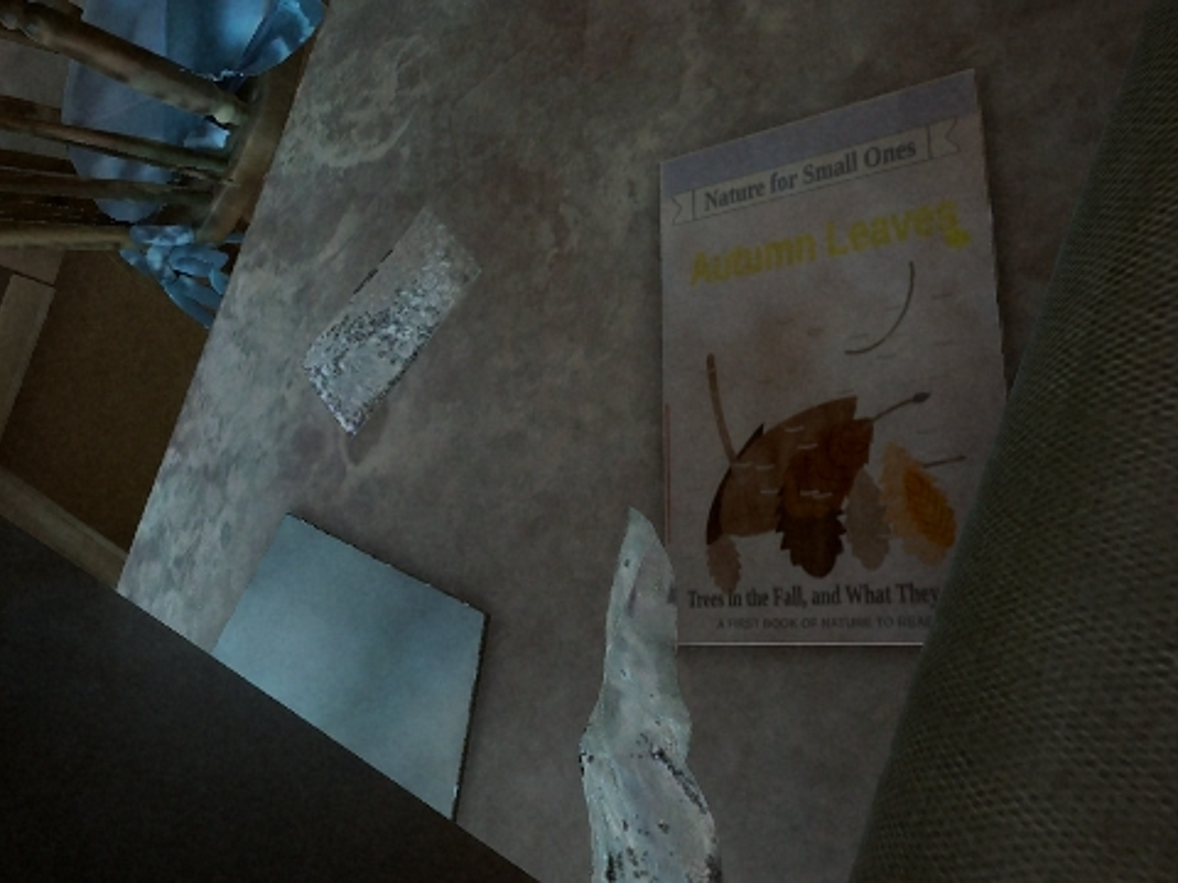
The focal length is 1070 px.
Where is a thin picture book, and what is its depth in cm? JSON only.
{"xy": [806, 506], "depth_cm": 44.2}
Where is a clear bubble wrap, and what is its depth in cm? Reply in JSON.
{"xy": [440, 278], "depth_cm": 59.5}
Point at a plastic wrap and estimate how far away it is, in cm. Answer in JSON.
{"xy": [641, 712], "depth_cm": 44.1}
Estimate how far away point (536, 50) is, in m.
0.604
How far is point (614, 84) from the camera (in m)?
0.563
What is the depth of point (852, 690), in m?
0.421
